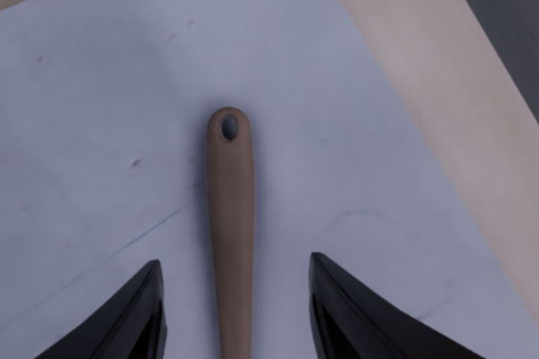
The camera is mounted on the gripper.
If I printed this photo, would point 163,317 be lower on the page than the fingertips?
Yes.

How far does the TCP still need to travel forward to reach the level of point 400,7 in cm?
Around 11.5 centimetres.

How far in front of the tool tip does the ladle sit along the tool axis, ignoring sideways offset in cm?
Around 3.8 centimetres.

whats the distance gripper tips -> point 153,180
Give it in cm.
Around 7.2 centimetres.

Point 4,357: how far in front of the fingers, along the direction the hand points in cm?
Around 2.9 centimetres.

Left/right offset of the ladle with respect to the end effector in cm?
Left by 0.2 centimetres.

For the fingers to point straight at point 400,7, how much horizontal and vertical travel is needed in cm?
Right by 10.4 centimetres, up by 8.8 centimetres.

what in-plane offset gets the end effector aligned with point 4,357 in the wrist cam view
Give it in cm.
Left by 11.6 centimetres, down by 8.0 centimetres.

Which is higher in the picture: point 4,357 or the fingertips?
The fingertips.

